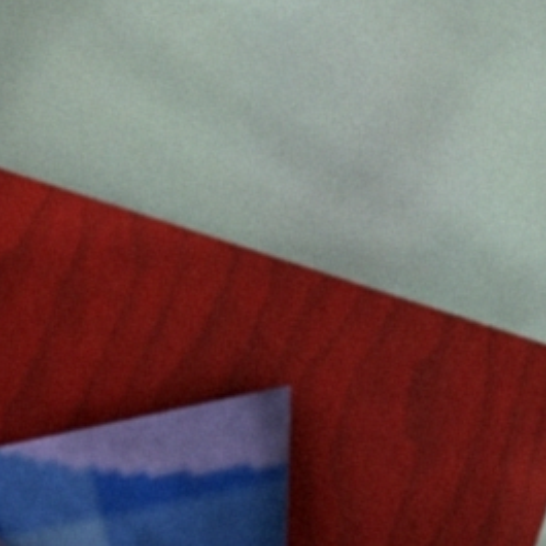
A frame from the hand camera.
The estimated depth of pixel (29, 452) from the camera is 13.2 cm.
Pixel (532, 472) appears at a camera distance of 13.7 cm.
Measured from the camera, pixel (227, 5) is 22.0 cm away.
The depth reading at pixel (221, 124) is 21.9 cm.
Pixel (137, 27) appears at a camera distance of 22.0 cm.
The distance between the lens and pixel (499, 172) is 21.7 cm.
